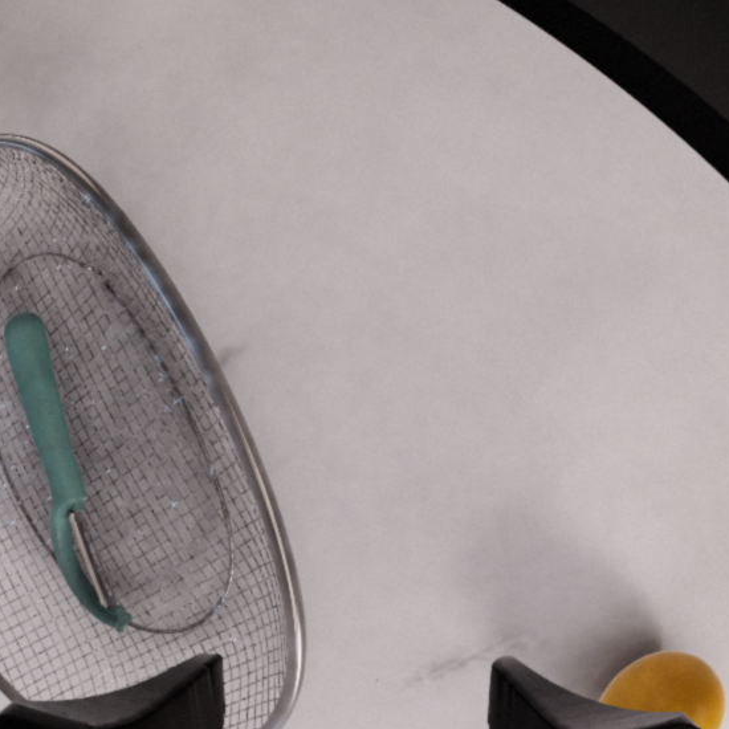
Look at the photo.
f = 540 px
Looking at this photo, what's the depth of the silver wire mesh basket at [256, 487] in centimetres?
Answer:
17.0 cm
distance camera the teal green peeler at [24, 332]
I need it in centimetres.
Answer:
22.7 cm
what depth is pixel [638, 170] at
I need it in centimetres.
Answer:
21.3 cm
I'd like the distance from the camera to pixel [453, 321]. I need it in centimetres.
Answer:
22.7 cm
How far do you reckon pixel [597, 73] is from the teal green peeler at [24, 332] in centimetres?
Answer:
30.1 cm
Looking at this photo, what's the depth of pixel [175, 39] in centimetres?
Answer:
24.6 cm
